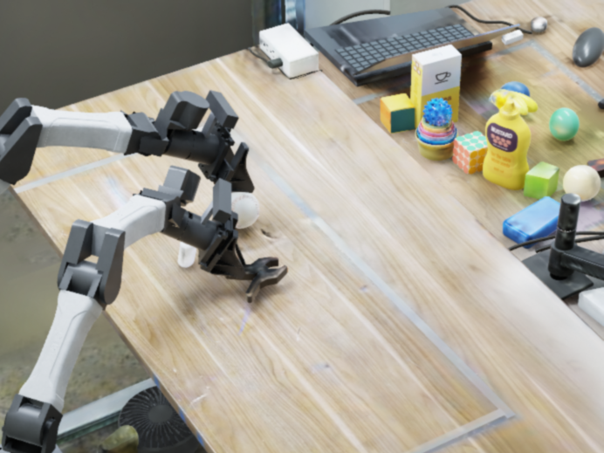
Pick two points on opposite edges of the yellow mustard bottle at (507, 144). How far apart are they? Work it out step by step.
Actual span ~ 8.6 cm
Edge pixels: (487, 143), (528, 145)
Span in pixels = sqrt((528 - 487)**2 + (145 - 143)**2) = 41 px
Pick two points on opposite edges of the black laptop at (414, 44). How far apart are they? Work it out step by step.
Actual span ~ 41.3 cm
Edge pixels: (327, 58), (510, 30)
Span in pixels = sqrt((510 - 327)**2 + (58 - 30)**2) = 185 px
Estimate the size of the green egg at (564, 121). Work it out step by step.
Actual span ~ 6.6 cm
Edge pixels: (564, 108), (564, 140)
Span in pixels = 140 - 108 = 32 px
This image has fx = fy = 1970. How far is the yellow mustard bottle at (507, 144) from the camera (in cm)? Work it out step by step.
Distance from the camera = focal length * actual span / span in pixels = 1970 * 8.6 / 41 = 413.2 cm
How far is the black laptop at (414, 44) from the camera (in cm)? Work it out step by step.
Distance from the camera = focal length * actual span / span in pixels = 1970 * 41.3 / 185 = 439.8 cm
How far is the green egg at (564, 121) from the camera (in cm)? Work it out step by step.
Distance from the camera = focal length * actual span / span in pixels = 1970 * 6.6 / 32 = 406.3 cm
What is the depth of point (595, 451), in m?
3.33
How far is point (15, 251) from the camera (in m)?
5.18
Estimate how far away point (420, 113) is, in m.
4.10
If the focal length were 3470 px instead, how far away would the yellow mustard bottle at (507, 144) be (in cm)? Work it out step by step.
Distance from the camera = focal length * actual span / span in pixels = 3470 * 8.6 / 41 = 727.9 cm
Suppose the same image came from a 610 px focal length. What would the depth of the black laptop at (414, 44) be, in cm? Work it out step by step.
Distance from the camera = focal length * actual span / span in pixels = 610 * 41.3 / 185 = 136.2 cm
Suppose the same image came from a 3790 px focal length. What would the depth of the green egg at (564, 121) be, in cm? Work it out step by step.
Distance from the camera = focal length * actual span / span in pixels = 3790 * 6.6 / 32 = 781.7 cm
